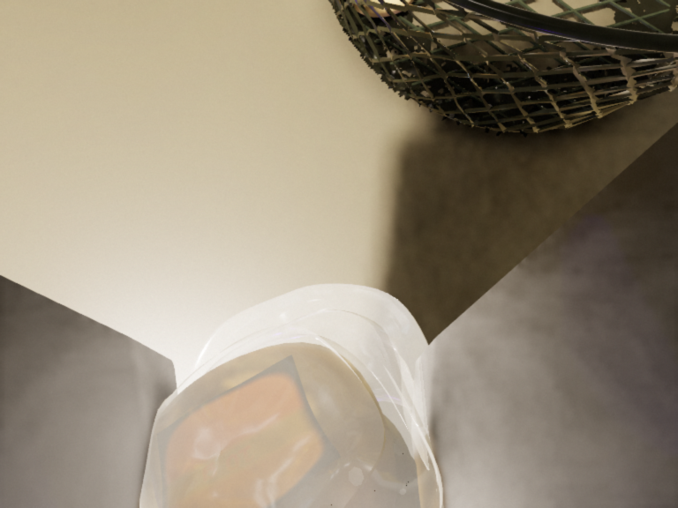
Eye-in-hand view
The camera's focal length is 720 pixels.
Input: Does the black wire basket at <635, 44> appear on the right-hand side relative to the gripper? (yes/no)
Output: yes
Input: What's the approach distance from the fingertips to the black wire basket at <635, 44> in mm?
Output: 46 mm
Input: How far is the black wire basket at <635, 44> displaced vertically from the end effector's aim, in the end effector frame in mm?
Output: up by 34 mm
